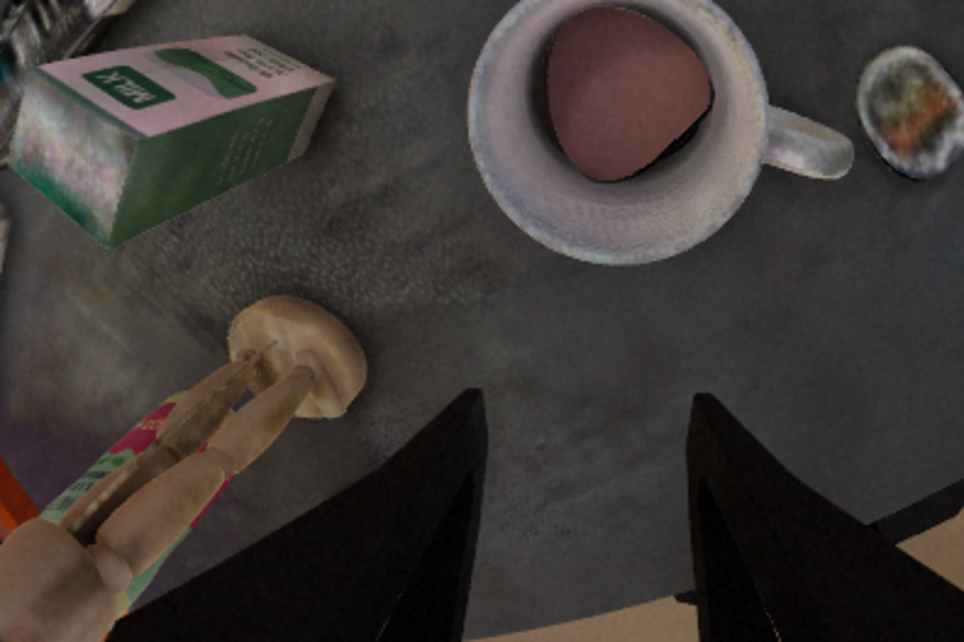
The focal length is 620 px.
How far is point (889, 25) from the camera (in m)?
0.22
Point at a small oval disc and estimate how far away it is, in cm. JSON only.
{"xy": [933, 115], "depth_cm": 22.4}
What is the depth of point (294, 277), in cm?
28.7
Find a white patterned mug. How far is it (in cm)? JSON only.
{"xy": [738, 152], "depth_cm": 16.6}
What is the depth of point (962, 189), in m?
0.23
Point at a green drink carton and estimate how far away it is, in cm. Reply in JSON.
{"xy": [218, 118], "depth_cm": 16.9}
